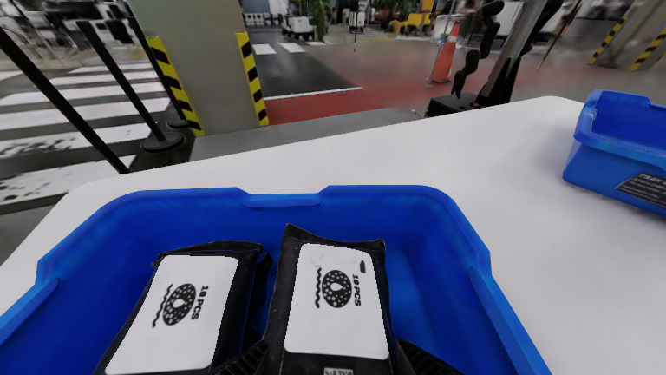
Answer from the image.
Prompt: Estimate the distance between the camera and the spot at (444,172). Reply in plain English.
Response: Its depth is about 13.3 inches.

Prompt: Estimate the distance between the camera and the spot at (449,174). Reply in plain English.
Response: Its depth is about 13.1 inches.

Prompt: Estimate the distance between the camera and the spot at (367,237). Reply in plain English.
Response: Its depth is about 8.5 inches.

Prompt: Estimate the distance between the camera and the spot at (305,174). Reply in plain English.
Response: Its depth is about 13.1 inches.

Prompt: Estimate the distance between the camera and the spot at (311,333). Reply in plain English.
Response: Its depth is about 4.0 inches.

